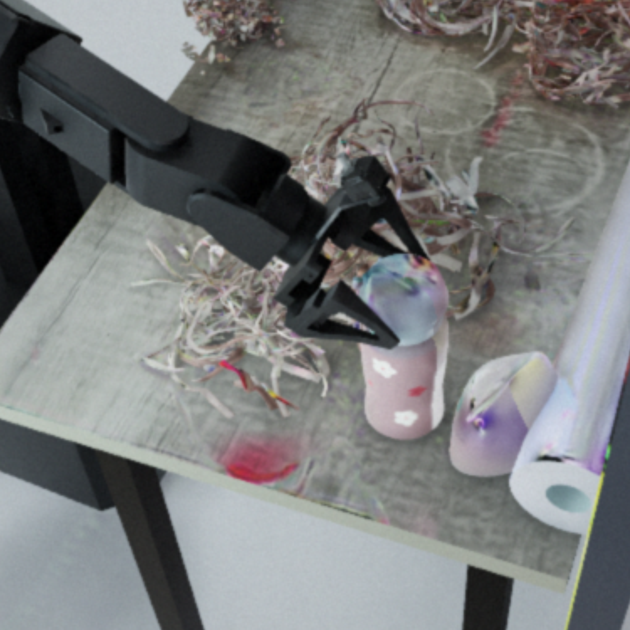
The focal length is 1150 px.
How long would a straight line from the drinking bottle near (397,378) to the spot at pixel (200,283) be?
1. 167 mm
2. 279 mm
2
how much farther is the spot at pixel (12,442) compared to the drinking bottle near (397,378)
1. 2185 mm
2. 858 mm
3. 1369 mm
2
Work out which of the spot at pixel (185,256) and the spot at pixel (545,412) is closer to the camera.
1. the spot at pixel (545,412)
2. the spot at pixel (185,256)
1
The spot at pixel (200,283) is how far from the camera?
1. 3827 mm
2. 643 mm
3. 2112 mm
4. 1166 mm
4
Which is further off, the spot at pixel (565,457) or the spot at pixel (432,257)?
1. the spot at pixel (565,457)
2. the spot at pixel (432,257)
2
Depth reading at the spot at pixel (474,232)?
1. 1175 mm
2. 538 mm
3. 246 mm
1
